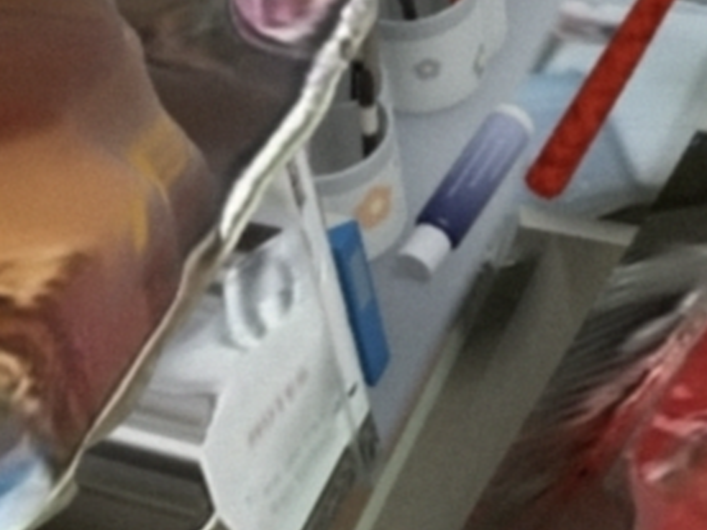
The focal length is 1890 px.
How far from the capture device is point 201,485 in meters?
0.832

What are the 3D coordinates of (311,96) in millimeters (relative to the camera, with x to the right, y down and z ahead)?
(-17, -69, 773)

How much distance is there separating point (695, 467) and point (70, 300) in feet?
1.254

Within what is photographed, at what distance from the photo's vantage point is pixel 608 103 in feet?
3.524

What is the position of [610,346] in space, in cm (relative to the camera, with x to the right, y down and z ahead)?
(13.0, 4.1, 95.5)

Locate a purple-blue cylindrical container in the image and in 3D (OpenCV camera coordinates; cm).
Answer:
[495, 160], at (8.4, -6.2, 111.2)

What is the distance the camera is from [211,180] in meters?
0.720

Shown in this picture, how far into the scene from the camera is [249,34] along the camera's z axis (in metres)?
0.767

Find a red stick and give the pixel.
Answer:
[603,90]

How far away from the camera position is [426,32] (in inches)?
44.44

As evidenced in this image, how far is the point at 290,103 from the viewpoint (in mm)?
762

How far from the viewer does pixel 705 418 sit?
91.1cm

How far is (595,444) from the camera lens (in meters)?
0.912
